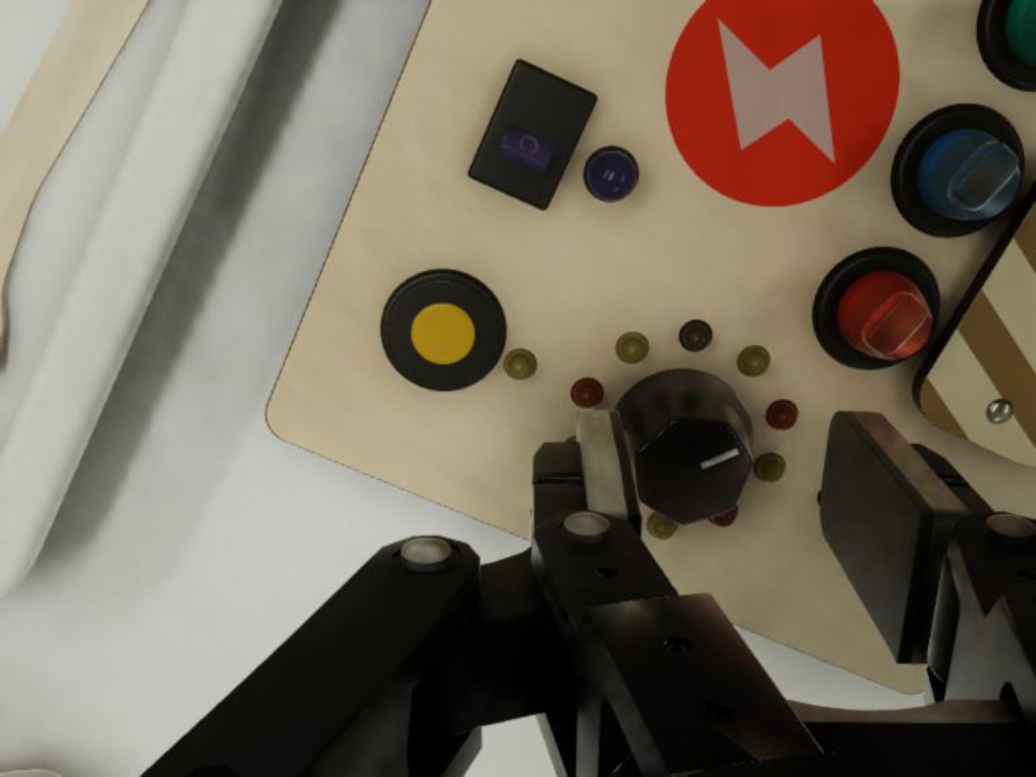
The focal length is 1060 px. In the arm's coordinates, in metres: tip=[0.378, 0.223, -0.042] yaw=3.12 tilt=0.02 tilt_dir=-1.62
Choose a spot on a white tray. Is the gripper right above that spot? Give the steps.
White tray: pixel (171, 104)
Where the gripper would land: (698, 429)
Error right in the picture ≈ -0.090 m
Error up in the picture ≈ 0.053 m
Picture right, in the arm's axes = (cos(yaw), sin(yaw)) = (cos(3.12), sin(3.12)) = (-1.000, 0.022)
Picture up, in the arm's axes = (-sin(yaw), cos(yaw)) = (-0.022, -1.000)
Move = error right × picture right + error up × picture up = -0.090 × (-1.000, 0.022) + 0.053 × (-0.022, -1.000) = (0.089, -0.055) m
New position = tip + move = (0.378, 0.223) + (0.089, -0.055) = (0.467, 0.168) m
Distance to move = √(0.089² + (-0.055)²) = 0.105 m
Lined up (within 0.02 m)? 0.105 ≥ 0.02, so no
